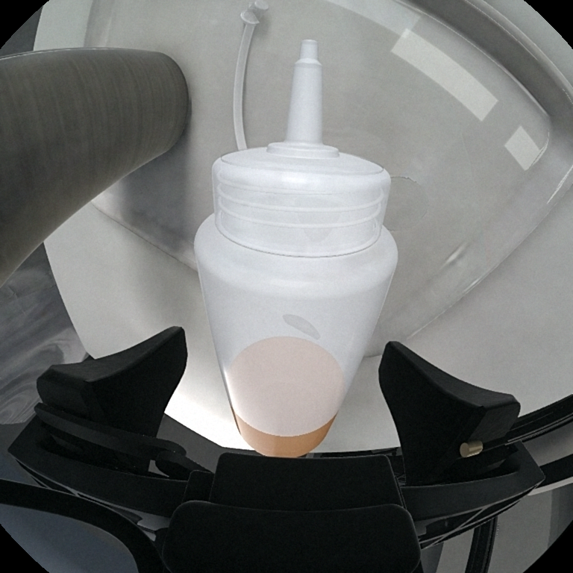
Operator: How far away from the viewer does the squeeze bottle at x=277, y=376 sit? In cm, please. Number only.
Robot: 7.8
Operator: How far away from the viewer does point x=365, y=107 sit? In cm, please. Number only.
Robot: 7.6
Operator: How far away from the viewer does point x=459, y=166 sit? In cm, please. Number only.
Robot: 7.7
Operator: How far away from the viewer does point x=48, y=206 sit? In cm, please. Number only.
Robot: 4.9
